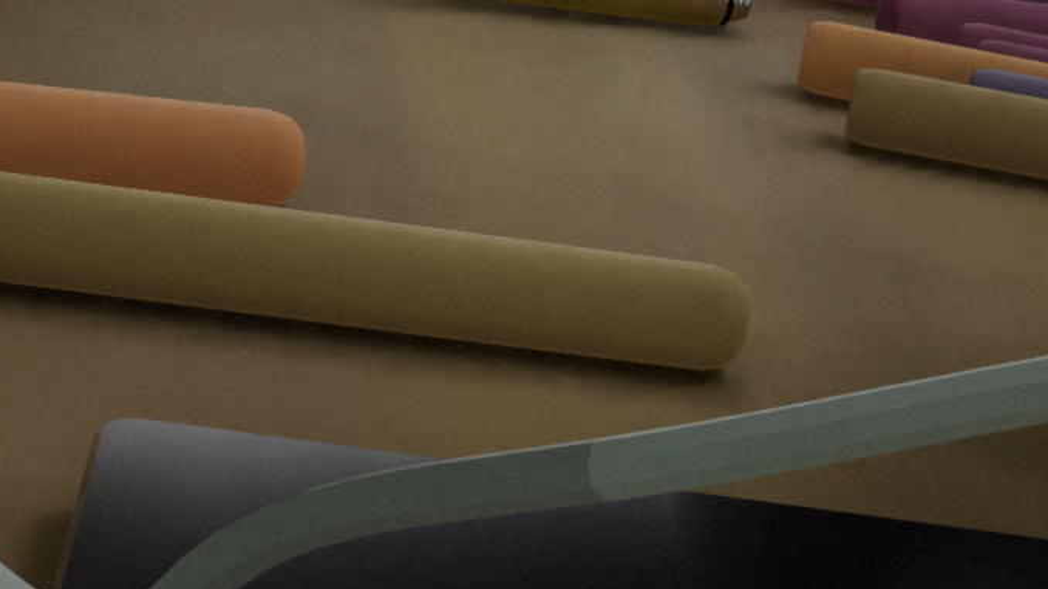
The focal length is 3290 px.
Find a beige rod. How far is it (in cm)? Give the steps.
Position in the image: (453, 280)
Endpoints: (333, 324), (347, 216)
Size in pixels = sqrt((347 - 333)**2 + (324 - 216)**2) = 109 px
Physical size ~ 1.3 cm
Depth = focal length * physical size / size in pixels = 3290 * 1.3 / 109 = 39.2 cm
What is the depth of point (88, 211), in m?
0.38
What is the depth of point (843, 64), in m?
0.56
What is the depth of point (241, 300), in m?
0.39
